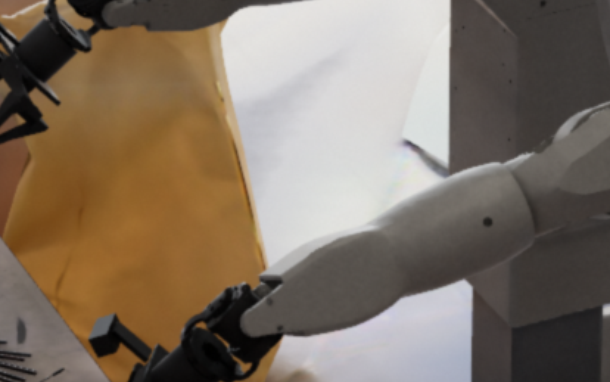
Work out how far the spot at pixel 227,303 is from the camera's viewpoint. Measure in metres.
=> 4.48
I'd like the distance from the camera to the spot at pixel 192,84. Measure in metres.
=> 5.76
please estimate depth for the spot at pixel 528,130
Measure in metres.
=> 4.98
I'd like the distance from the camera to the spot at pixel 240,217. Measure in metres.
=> 5.88
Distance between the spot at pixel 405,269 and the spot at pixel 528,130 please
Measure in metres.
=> 0.51
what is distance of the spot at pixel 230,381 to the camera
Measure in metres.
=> 4.53
